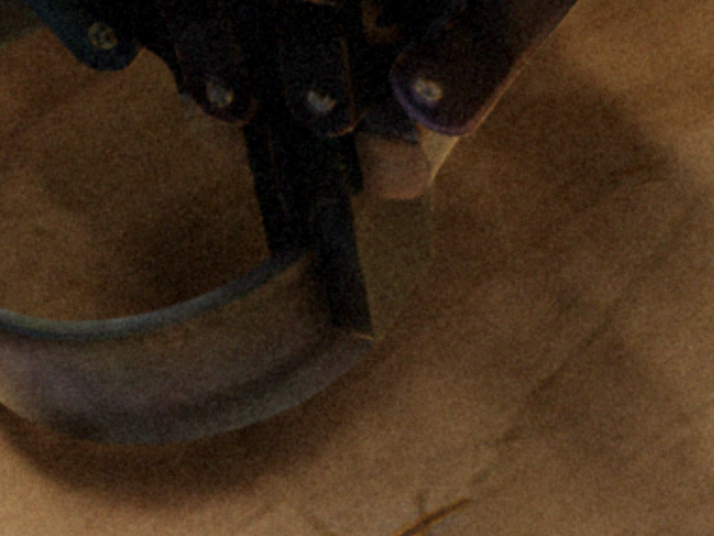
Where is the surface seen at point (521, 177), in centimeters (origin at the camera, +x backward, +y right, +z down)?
(-60.0, 2.7, -1.5)

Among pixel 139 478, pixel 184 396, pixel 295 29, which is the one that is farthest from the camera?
pixel 139 478

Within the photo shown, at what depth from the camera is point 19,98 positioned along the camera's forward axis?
2.037 feet

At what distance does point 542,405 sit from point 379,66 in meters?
0.085

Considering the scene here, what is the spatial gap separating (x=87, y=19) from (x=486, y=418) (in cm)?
9.7

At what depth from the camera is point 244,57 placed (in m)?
0.516

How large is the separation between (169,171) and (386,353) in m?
0.052

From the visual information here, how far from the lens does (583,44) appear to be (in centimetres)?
61.4

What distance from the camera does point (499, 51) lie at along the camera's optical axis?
1.607ft

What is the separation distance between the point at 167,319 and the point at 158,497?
0.053m

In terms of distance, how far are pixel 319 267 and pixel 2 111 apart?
0.101 m

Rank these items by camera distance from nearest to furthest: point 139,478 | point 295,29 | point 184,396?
1. point 295,29
2. point 184,396
3. point 139,478

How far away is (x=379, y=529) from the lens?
566 millimetres

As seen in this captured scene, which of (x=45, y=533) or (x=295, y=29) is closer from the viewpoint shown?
(x=295, y=29)

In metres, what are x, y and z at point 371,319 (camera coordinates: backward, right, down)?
(-0.540, 0.002, 0.008)

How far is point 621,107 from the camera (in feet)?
1.988

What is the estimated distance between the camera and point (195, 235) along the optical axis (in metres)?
0.601

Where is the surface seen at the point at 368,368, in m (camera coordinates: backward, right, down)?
(-0.583, 0.002, 0.016)

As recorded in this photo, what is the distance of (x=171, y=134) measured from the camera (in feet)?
2.011

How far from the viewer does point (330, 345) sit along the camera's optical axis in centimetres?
54.7

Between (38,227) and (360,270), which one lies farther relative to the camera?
(38,227)

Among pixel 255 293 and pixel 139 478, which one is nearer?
pixel 255 293

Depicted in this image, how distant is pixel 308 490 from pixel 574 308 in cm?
5.2
